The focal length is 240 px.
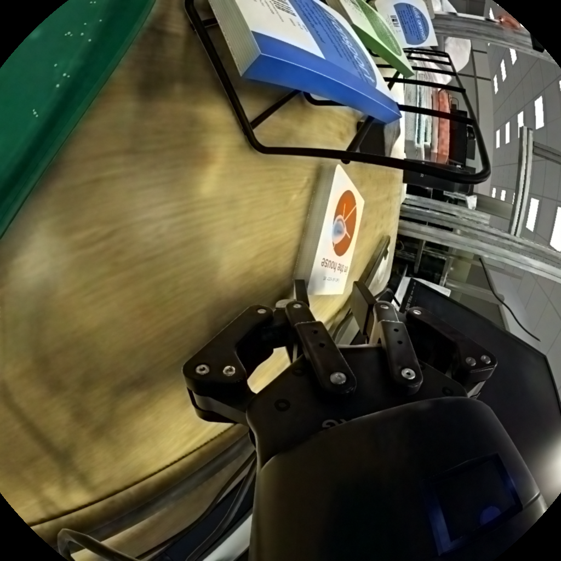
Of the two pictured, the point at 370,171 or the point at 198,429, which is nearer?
the point at 198,429

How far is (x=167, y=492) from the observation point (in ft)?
0.303

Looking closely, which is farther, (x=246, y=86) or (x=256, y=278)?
(x=256, y=278)

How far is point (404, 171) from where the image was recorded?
560mm

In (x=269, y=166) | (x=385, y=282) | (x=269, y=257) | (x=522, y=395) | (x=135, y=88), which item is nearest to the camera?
(x=135, y=88)

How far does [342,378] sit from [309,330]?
0.029m

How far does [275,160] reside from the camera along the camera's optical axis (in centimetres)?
12.8

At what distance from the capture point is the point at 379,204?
0.346 metres

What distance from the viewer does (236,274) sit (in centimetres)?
12.7

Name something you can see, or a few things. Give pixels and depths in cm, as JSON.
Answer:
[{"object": "black wire holder", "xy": [375, 159], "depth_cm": 8.1}]

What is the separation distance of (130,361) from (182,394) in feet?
0.133

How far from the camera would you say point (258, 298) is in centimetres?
14.9

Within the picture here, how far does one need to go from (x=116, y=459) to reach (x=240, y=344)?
3.77 inches

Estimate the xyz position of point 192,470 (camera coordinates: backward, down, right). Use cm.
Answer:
(-11.3, 12.0, -5.5)

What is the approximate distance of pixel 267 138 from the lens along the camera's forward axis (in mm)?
117

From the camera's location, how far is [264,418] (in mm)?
64

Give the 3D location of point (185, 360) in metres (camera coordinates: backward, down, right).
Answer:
(-0.111, 0.040, -0.048)

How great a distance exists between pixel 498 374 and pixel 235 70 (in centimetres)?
48.8
